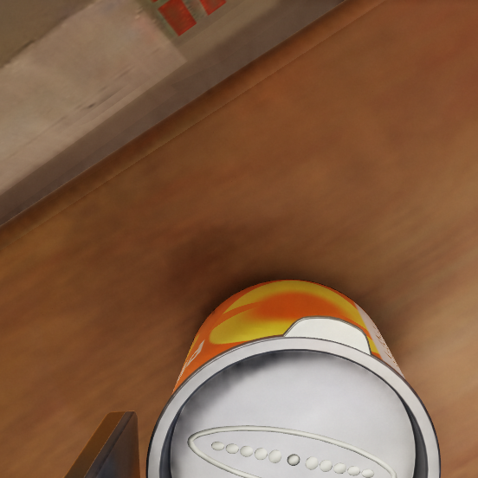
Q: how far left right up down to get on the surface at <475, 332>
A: Right: 50mm; up: 13mm
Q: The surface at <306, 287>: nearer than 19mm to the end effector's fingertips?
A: No
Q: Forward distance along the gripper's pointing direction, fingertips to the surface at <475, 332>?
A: 36mm
